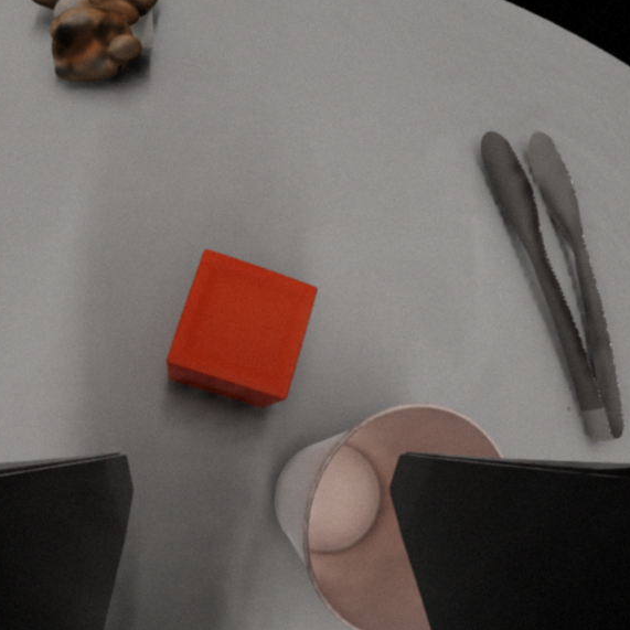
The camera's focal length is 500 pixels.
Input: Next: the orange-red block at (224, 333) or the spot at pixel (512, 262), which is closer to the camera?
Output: the orange-red block at (224, 333)
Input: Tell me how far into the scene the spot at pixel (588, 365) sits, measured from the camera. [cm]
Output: approximately 30.7 cm
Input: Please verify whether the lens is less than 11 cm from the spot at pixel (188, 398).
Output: no
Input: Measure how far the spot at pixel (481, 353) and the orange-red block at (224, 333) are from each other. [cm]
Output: approximately 17.6 cm
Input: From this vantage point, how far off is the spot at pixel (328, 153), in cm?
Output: approximately 31.7 cm
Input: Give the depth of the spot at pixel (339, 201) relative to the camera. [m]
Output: approximately 0.309 m
